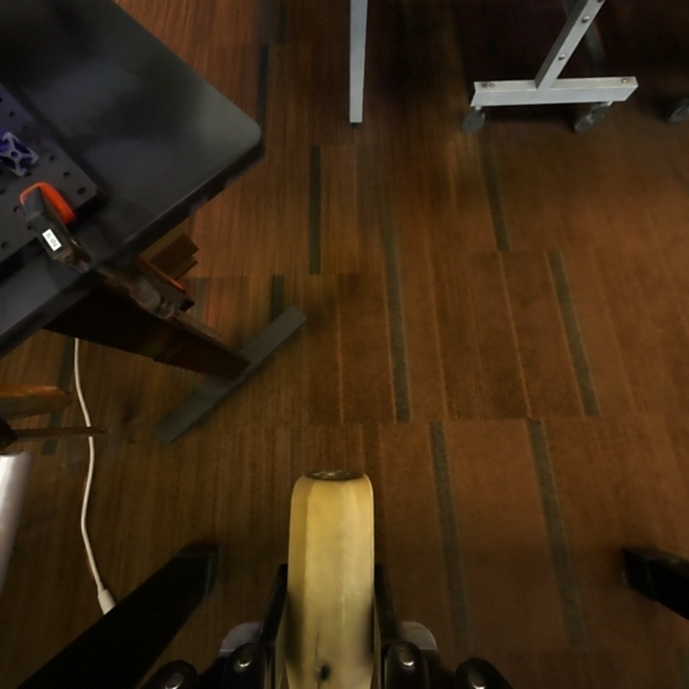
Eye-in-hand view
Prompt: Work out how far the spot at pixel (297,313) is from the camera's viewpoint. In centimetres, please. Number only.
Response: 91.9

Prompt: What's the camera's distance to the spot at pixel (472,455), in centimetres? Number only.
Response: 89.7

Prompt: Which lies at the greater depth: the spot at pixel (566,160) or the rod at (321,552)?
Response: spot at pixel (566,160)

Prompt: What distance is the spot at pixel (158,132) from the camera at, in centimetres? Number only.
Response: 28.0

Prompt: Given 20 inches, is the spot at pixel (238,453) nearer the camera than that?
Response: no

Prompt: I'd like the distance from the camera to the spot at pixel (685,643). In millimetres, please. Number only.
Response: 776

